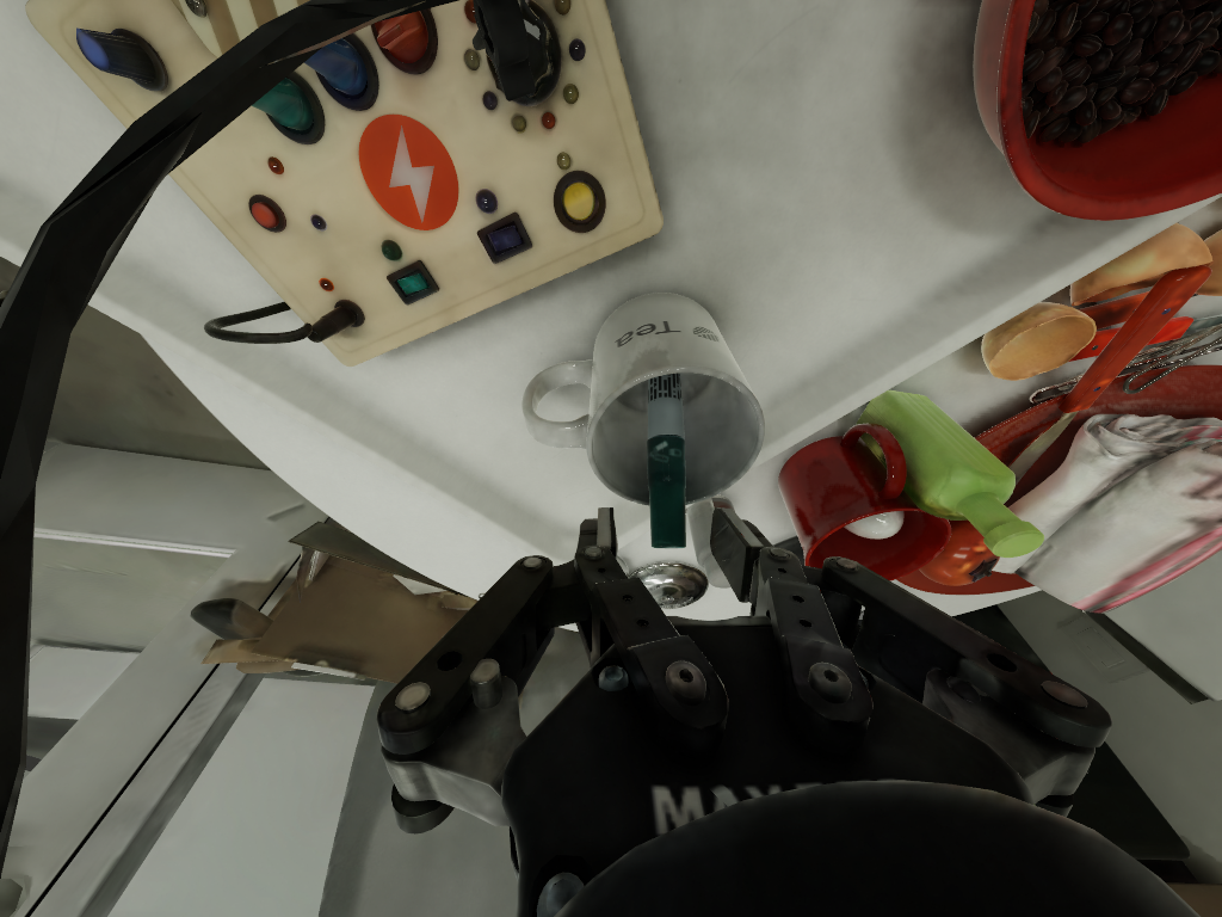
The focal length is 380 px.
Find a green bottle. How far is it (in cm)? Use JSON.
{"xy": [970, 490], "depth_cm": 20.8}
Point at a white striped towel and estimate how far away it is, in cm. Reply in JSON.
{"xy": [1072, 564], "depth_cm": 30.5}
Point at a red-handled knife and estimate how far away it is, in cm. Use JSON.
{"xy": [1152, 314], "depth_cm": 19.4}
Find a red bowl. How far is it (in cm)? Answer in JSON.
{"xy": [1170, 165], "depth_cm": 15.5}
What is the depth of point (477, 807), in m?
0.066
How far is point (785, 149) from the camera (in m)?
0.183
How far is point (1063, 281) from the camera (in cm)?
19.4
